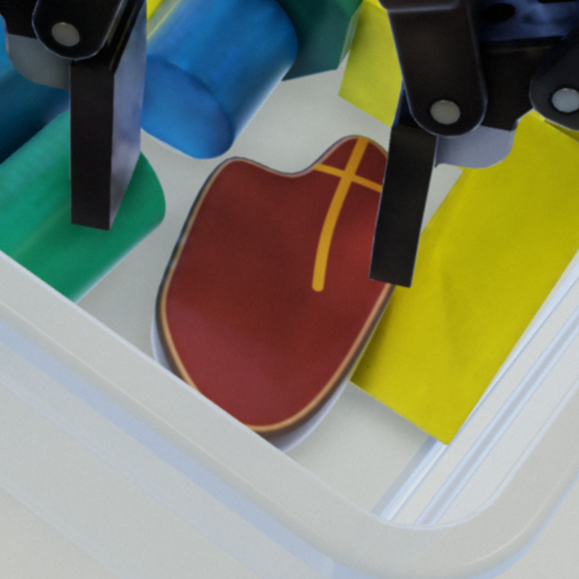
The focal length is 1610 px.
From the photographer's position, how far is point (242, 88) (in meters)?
0.328

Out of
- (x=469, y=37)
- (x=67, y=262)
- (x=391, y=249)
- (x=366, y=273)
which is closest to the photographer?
(x=469, y=37)

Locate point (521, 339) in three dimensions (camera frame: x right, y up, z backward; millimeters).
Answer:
(47, -10, -325)

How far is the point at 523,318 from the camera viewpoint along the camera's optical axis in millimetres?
318

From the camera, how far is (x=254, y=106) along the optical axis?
334 millimetres

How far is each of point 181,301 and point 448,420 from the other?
0.188 ft

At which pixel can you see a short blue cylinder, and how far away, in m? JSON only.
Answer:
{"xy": [195, 98], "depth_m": 0.327}

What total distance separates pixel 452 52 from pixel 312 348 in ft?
0.278

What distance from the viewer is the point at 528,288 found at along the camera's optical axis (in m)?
0.319

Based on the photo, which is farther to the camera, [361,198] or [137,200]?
[361,198]

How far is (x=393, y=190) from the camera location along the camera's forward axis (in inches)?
10.52

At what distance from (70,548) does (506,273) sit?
0.101 metres

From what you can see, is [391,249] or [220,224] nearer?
[391,249]

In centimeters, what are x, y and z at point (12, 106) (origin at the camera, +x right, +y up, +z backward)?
(-5.4, 3.6, -31.4)

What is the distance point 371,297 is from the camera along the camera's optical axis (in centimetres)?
31.7

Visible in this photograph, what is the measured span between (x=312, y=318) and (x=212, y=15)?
6.7cm

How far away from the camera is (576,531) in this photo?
1.032ft

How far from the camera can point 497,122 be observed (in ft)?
0.840
